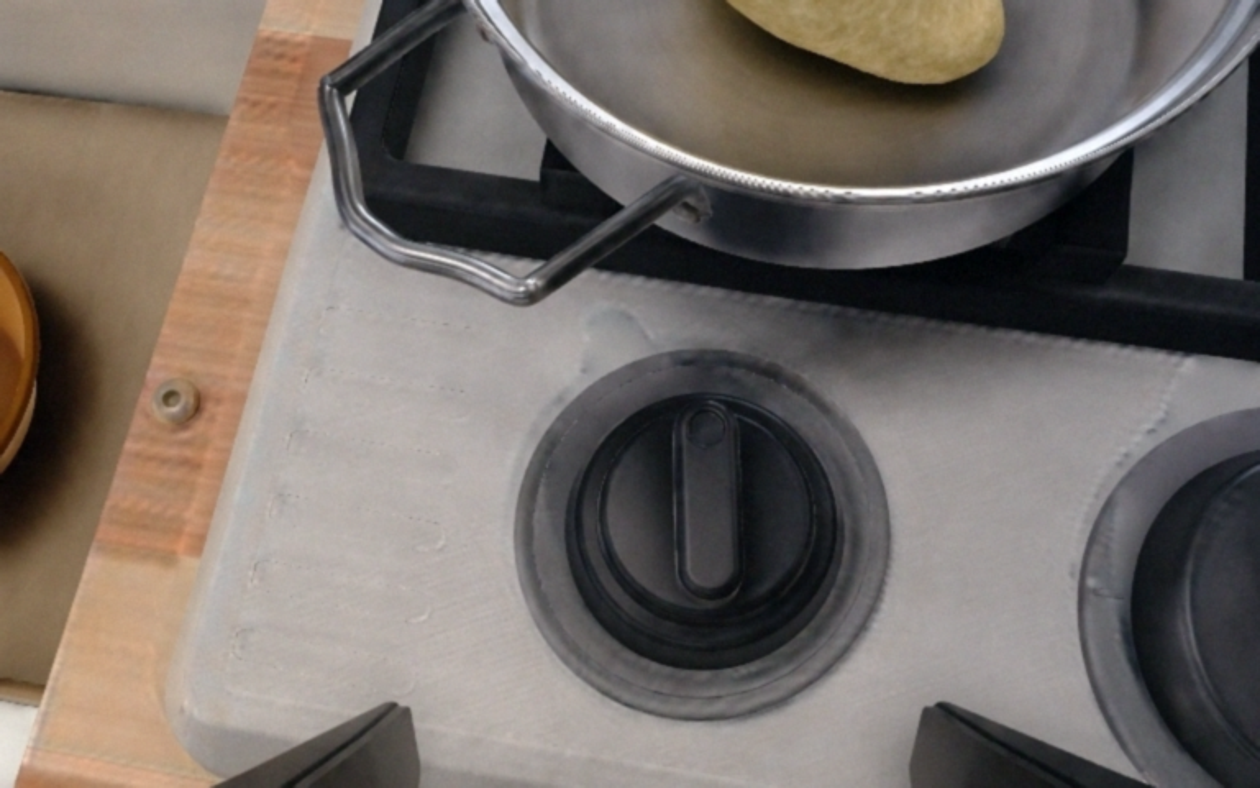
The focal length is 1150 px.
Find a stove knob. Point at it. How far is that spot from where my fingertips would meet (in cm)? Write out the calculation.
Where the fingertips would meet: at (665, 733), depth ≈ 12.3 cm
Stove knob: at (670, 494), depth ≈ 13.9 cm
Ahead = object depth - fingertip depth = 13.9 - 12.3 = 1.6 cm
Right of the fingertips ≈ 0.1 cm
Down from the fingertips ≈ -2.4 cm
Straight-line distance = sqrt(ahead^2 + right^2 + down^2) = sqrt(1.6^2 + 0.1^2 + (-2.4)^2) = 2.9 cm
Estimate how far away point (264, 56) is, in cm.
19.1
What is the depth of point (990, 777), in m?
0.098
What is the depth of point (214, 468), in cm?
17.0
